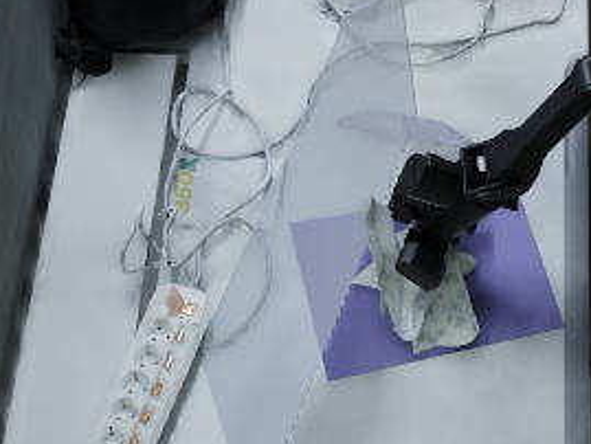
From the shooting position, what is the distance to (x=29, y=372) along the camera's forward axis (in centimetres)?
264.3

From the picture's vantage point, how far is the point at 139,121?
113.54 inches

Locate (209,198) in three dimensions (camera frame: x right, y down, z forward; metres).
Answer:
(-0.120, -0.032, 2.790)

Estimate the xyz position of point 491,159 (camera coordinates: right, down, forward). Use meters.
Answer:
(0.246, -0.079, 2.485)

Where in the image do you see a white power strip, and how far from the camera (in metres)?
(157, 348), 2.605 metres

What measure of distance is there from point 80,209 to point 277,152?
0.957 feet

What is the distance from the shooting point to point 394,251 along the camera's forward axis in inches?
105.74

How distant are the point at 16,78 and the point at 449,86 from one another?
0.64m

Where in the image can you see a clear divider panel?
[295,291]

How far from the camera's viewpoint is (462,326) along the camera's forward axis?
262.1 centimetres

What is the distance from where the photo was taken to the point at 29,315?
2697 mm

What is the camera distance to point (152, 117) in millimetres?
2887

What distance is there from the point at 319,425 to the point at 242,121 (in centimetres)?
52.0

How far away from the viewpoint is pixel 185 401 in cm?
260.3

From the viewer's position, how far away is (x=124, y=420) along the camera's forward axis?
2.56 meters

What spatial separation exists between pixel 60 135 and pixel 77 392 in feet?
1.44
